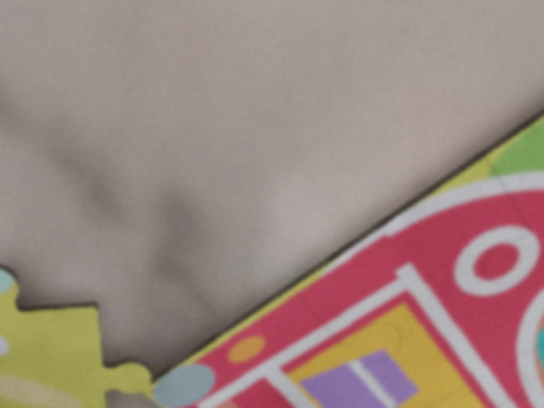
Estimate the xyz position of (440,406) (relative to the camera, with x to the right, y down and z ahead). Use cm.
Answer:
(3.9, 5.5, 13.7)

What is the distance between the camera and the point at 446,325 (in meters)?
0.127

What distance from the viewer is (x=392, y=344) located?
0.126 metres

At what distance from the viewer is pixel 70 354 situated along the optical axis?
0.102m

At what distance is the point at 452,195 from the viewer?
0.376 ft

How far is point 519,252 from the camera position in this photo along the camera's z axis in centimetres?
12.5

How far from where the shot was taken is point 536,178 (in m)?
0.118

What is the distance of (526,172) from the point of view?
0.384 feet

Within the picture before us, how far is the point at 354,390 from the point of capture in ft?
0.421

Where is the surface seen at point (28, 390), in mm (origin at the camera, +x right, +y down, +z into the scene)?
(-64, 50, 102)

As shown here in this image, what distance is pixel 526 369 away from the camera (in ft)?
0.455
